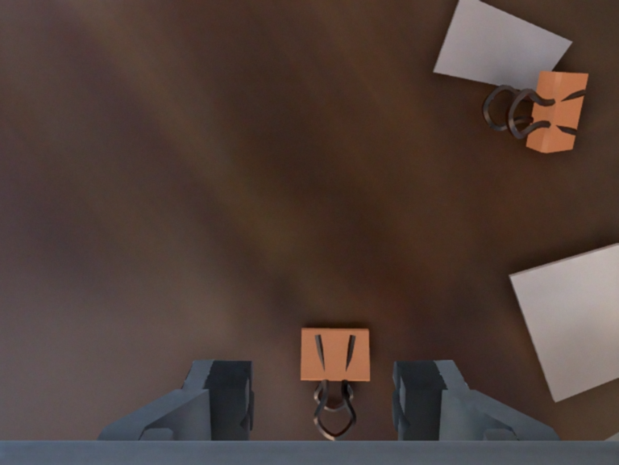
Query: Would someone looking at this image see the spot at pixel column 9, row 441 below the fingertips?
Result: Yes.
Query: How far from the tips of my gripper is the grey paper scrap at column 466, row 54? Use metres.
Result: Approx. 0.091 metres.
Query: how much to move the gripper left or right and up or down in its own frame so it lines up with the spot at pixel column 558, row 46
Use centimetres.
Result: Right by 5.9 centimetres, then up by 8.5 centimetres.
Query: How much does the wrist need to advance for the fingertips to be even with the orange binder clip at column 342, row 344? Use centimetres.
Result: Approx. 1.2 centimetres.
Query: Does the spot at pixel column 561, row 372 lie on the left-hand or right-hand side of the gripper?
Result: Right.
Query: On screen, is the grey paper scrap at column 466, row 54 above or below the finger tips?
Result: Above.
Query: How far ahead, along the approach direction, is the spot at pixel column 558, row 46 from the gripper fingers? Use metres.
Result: Approx. 0.014 metres.
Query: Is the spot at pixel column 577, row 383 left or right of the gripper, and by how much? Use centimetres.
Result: Right by 7.3 centimetres.
